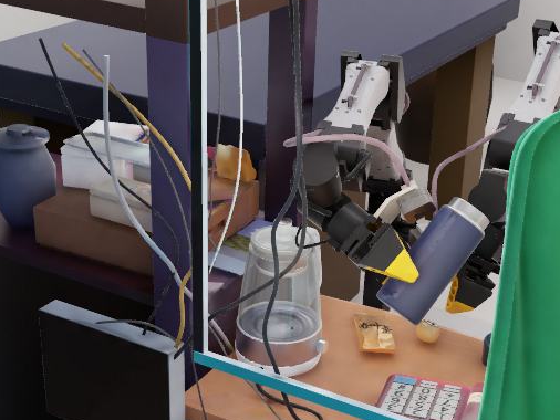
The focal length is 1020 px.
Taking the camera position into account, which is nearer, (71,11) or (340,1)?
(71,11)

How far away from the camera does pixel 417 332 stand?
1535 millimetres

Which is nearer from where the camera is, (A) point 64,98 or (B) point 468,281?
(A) point 64,98

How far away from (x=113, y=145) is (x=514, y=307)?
0.734 meters

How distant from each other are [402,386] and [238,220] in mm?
407

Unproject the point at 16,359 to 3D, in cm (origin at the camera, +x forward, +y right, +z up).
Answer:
(166.9, -42.8, -24.4)

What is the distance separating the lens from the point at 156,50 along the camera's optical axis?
1.275 m

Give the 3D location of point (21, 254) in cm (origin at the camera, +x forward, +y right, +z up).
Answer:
(154.1, -38.4, -6.8)

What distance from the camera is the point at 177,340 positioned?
4.316ft

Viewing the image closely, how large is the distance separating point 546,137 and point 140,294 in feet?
2.162

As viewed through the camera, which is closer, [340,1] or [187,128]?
[187,128]

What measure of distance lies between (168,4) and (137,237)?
36.1 centimetres

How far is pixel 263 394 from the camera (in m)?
1.386

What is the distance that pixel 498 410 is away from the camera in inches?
44.94

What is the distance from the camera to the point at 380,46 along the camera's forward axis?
7.422ft

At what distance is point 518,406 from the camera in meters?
1.154

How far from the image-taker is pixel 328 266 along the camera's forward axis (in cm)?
238.4
